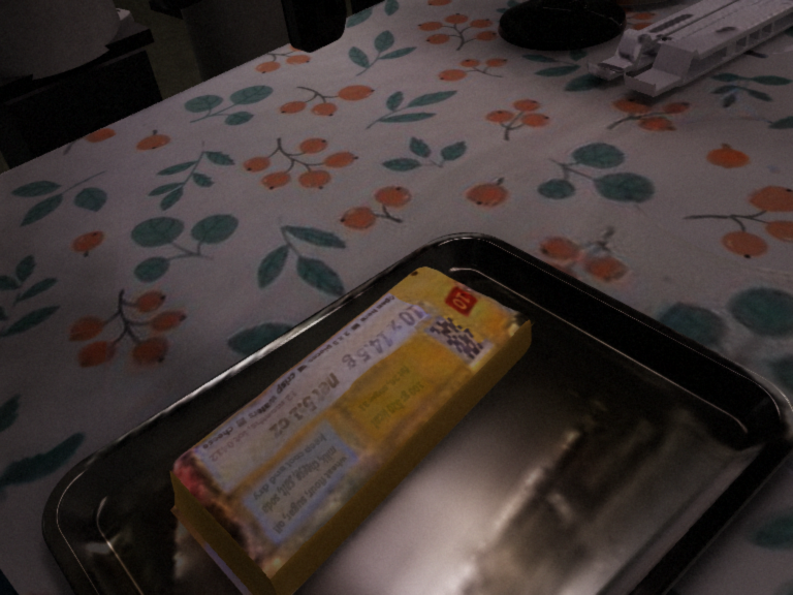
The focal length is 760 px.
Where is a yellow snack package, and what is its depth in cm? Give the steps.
Pixel: (298, 429)
Opposite edges: (207, 553), (471, 289)
Apparent size = √((471 - 207)² + (553 - 289)²) = 373 px
Real size ≈ 16.8 cm
Distance from the camera = focal length × real size / apparent size = 760 × 16.8 / 373 = 34.2 cm
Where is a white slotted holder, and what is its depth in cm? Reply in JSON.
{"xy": [691, 30], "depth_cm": 58.5}
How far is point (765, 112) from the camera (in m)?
0.52
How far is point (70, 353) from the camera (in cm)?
41.3
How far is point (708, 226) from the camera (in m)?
0.43
